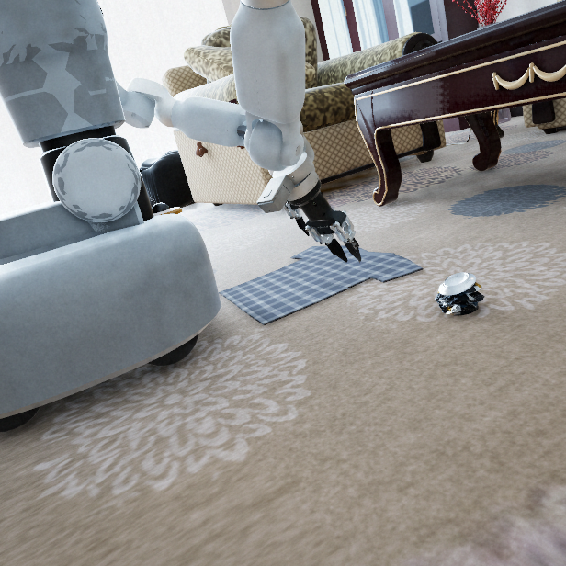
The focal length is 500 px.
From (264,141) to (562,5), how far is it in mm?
760

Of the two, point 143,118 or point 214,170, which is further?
point 214,170

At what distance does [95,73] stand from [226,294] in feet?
1.909

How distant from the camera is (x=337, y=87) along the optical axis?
223.6cm

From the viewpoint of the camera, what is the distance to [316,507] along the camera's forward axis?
50.6 centimetres

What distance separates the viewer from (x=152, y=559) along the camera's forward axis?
497 mm

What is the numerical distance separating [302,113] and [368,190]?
17.36 inches

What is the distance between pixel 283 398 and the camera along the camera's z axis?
2.373ft

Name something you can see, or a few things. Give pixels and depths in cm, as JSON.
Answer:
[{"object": "coffee table", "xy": [489, 83], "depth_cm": 129.3}, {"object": "small crumpled container", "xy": [461, 288], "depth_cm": 81.4}]

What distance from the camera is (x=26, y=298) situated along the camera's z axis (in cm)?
74.4

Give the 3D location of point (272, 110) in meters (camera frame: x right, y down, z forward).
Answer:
(-0.016, -0.270, 0.784)

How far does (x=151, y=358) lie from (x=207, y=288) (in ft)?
0.536

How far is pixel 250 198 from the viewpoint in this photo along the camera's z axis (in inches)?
92.08

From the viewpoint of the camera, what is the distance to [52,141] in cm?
88.4

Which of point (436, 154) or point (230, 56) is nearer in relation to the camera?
point (230, 56)

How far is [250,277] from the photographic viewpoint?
1.371 m

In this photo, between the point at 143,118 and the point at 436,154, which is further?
the point at 436,154

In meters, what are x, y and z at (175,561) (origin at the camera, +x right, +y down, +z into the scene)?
(-0.105, 0.270, 0.486)
